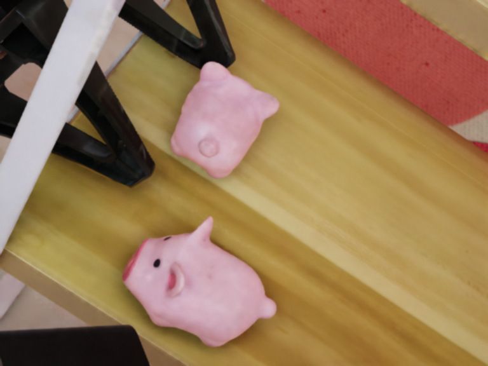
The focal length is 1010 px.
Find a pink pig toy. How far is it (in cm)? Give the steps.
Location: (173, 281)
Edges: (159, 237), (234, 337)
Span in pixels = sqrt((234 - 159)^2 + (337 - 237)^2) = 125 px
True span ≈ 4.2 cm
Depth = focal length * true span / span in pixels = 1010 * 4.2 / 125 = 33.9 cm
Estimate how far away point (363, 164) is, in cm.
44.1
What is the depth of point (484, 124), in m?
0.707
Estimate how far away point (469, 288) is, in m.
0.425
